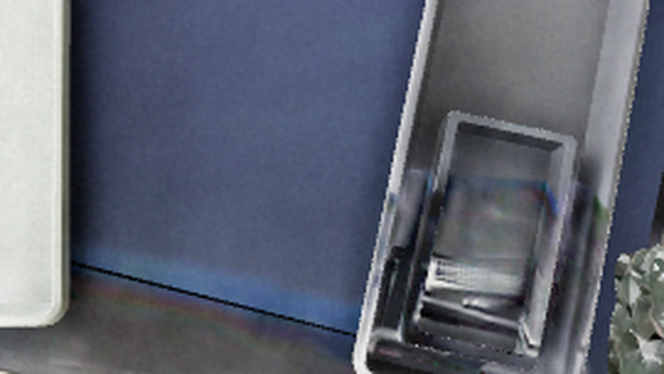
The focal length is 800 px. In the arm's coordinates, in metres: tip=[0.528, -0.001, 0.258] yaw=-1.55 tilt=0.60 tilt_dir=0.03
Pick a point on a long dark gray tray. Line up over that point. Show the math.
Long dark gray tray: at (512, 202)
Going straight down, the gripper lands at: (275, 313)
Offset right in the image ~ 0.053 m
Offset up in the image ~ 0.025 m
Image right, in the arm's axes = (cos(yaw), sin(yaw)) = (cos(-1.55), sin(-1.55)) = (0.021, -1.000)
Image up, in the arm's axes = (-sin(yaw), cos(yaw)) = (1.000, 0.021)
Move = offset right * image right + offset up * image up = 0.053 * (0.021, -1.000) + 0.025 * (1.000, 0.021) = (0.026, -0.052) m
Goal = tip + move = (0.528, -0.001) + (0.026, -0.052) = (0.554, -0.053) m
Length of the move = sqrt(0.026**2 + (-0.052)**2) = 0.058 m
Lined up to begin with (within 0.02 m)? 0.058 >= 0.02, so no
